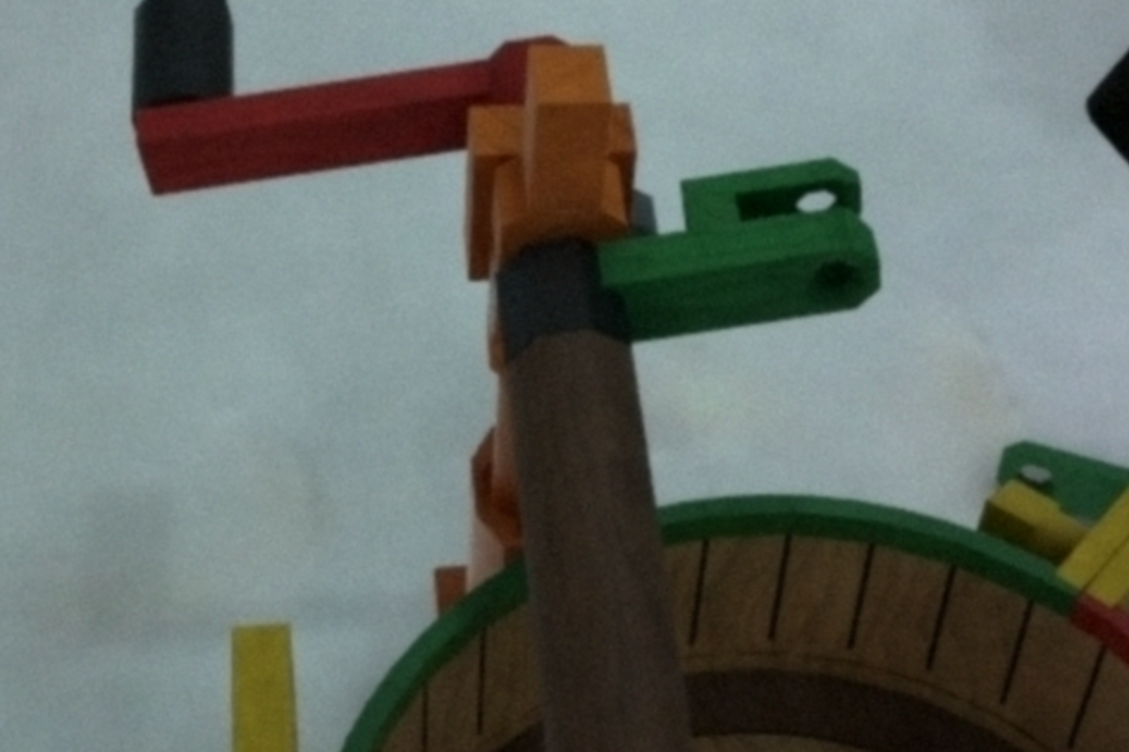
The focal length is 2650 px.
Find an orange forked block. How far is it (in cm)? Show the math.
Position in the image: (585, 182)
Edge pixels: (494, 195), (622, 195)
Apparent span = 622 - 494 = 128 px
Physical span ≈ 2.5 cm
Distance from the camera = focal length × physical span / apparent span = 2650 × 2.5 / 128 = 51.8 cm
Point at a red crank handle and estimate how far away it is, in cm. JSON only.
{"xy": [266, 130], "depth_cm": 54.1}
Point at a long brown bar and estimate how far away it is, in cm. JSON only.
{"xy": [612, 631], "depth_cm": 44.1}
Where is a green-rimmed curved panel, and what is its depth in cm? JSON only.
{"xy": [963, 581], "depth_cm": 56.3}
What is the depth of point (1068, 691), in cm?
56.5
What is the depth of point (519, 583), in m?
0.540
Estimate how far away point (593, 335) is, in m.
0.487
